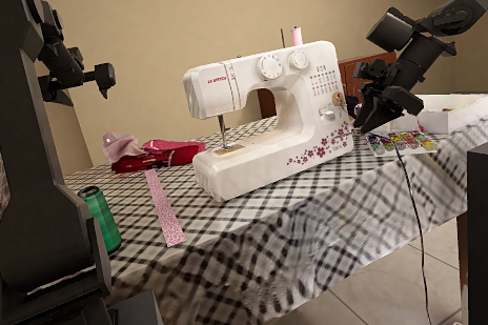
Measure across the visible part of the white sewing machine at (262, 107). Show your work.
Physical size ≈ 27.0 cm
Edge pixels: (243, 57), (289, 175)
Size in pixels = sqrt((289 - 243)^2 + (175 - 57)^2) = 127 px
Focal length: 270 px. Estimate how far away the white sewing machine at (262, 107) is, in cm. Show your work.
Distance from the camera = focal length * physical size / size in pixels = 270 * 27.0 / 127 = 57.4 cm
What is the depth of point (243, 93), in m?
0.55
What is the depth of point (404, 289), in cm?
113.2
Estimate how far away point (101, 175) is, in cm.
95.0
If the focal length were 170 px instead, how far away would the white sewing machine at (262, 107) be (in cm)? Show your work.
Distance from the camera = focal length * physical size / size in pixels = 170 * 27.0 / 127 = 36.1 cm
